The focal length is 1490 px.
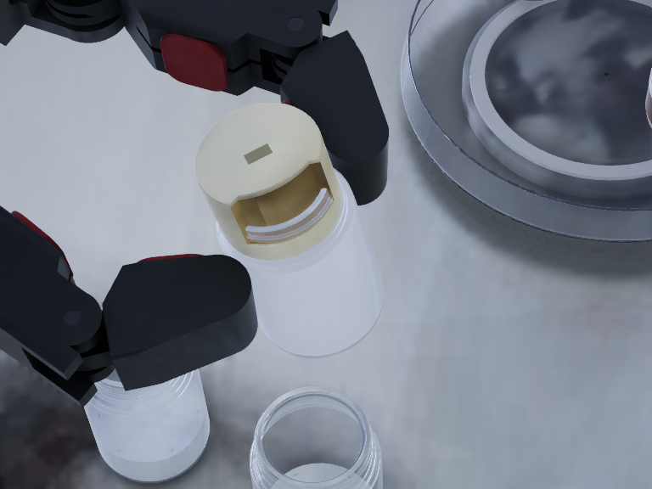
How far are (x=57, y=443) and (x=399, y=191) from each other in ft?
0.716

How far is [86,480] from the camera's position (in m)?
0.685

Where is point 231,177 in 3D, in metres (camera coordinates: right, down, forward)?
(-0.033, -0.023, 0.521)

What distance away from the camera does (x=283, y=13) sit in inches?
22.83

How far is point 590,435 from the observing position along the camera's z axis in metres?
0.688

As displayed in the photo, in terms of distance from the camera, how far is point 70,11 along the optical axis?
0.603 m

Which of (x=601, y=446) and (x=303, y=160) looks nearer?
(x=303, y=160)

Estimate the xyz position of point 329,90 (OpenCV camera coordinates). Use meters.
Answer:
(0.001, -0.059, 0.567)

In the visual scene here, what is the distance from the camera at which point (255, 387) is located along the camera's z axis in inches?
27.95

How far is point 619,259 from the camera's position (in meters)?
0.744

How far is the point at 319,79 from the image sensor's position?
56.9 centimetres

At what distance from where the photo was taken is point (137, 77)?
830 mm

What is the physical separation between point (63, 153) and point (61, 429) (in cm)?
16.9

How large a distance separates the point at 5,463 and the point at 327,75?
255mm

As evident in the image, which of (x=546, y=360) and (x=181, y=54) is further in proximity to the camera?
(x=546, y=360)

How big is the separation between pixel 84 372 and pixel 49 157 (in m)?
0.267

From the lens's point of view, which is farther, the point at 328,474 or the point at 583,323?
the point at 583,323
